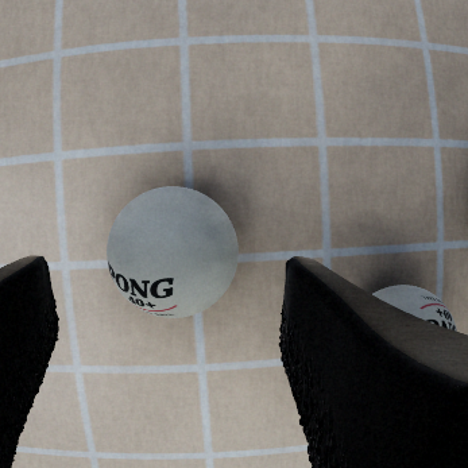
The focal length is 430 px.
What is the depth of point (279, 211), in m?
0.15
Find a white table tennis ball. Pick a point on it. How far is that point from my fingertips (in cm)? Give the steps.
Where the fingertips would meet: at (168, 289), depth ≈ 10.1 cm
White table tennis ball: at (174, 248), depth ≈ 11.0 cm
Forward = object depth - fingertip depth = 11.0 - 10.1 = 0.9 cm
Right of the fingertips ≈ 0.1 cm
Down from the fingertips ≈ -0.9 cm
Straight-line distance = √(forward² + right² + down²) = √(0.9² + 0.1² + (-0.9)²) = 1.3 cm
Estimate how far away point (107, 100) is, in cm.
14.6
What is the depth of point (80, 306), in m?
0.15
